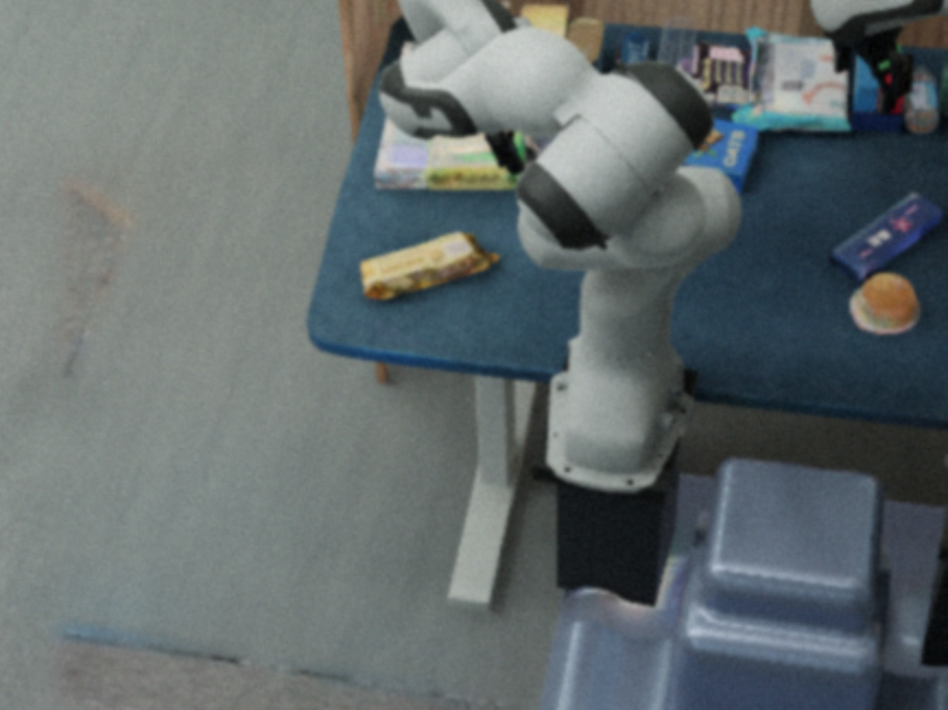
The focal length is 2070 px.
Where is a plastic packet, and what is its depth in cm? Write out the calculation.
Pixel: (818, 92)
Endpoints: (749, 78), (847, 93)
Size in the image = √((847 − 749)² + (93 − 78)²) = 99 px
True size ≈ 14.6 cm
Distance = focal length × true size ÷ size in the image = 2070 × 14.6 ÷ 99 = 305.3 cm
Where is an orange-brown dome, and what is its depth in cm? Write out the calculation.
Pixel: (870, 309)
Endpoints: (850, 303), (919, 303)
Size in the image = 919 − 850 = 69 px
True size ≈ 9.0 cm
Distance = focal length × true size ÷ size in the image = 2070 × 9.0 ÷ 69 = 270.0 cm
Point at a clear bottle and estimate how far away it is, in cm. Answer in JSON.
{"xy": [920, 105], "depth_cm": 292.7}
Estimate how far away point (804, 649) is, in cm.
249.3
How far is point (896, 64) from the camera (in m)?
2.582
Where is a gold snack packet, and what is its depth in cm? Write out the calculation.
Pixel: (383, 285)
Endpoints: (365, 284), (482, 247)
Size in the image = √((482 − 365)² + (284 − 247)²) = 123 px
True size ≈ 17.6 cm
Distance = focal length × true size ÷ size in the image = 2070 × 17.6 ÷ 123 = 296.2 cm
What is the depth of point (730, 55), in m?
3.089
